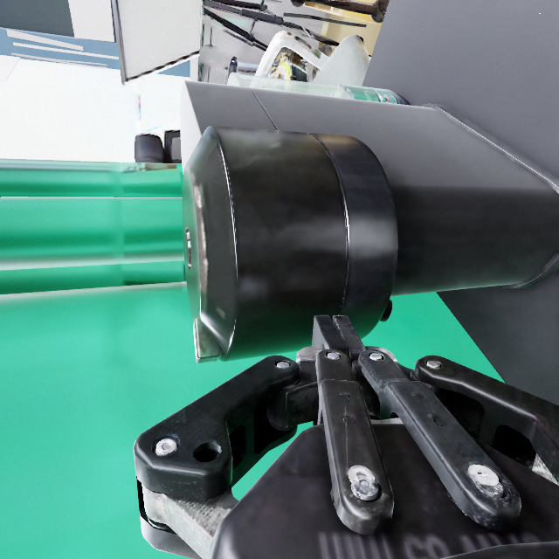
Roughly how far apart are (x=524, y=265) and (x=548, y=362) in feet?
0.333

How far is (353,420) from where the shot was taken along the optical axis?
8.6 cm

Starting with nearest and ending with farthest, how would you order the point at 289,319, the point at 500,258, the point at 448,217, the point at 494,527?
the point at 494,527 < the point at 289,319 < the point at 448,217 < the point at 500,258

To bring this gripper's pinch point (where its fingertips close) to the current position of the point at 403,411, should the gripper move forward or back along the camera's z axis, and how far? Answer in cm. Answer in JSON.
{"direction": "back", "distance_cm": 7.9}

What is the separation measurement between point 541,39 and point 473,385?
35.4cm

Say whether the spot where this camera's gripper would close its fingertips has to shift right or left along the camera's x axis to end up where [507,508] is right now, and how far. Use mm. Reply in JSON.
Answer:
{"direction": "right", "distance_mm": 18}

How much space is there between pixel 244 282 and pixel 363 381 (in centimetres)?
7.3

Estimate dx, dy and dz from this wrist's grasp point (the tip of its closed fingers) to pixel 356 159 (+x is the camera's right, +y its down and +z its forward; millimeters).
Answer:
(19, -95, 28)

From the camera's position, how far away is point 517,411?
0.332 ft

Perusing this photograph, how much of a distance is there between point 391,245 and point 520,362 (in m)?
0.251

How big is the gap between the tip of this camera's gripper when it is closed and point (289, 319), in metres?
0.026

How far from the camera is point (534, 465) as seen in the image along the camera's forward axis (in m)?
0.096

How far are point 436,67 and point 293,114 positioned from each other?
0.237 metres

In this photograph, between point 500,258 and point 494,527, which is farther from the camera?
point 500,258

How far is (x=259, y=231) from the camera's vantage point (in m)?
0.169

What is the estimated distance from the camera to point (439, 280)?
0.894 ft

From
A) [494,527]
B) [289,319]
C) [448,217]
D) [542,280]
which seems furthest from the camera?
[542,280]

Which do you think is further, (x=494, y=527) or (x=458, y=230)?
(x=458, y=230)

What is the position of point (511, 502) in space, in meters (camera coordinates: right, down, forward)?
(0.044, 0.042, 0.067)

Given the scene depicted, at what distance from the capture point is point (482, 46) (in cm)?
36.1

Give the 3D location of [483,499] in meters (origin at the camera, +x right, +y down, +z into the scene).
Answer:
(0.039, 0.042, 0.067)

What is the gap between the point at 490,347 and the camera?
14.82 inches

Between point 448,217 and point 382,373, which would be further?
point 448,217

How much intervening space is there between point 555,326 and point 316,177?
0.275m

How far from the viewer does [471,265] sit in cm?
26.9

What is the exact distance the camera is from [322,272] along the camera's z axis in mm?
183

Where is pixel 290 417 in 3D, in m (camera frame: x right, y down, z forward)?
(0.004, 0.046, 0.118)
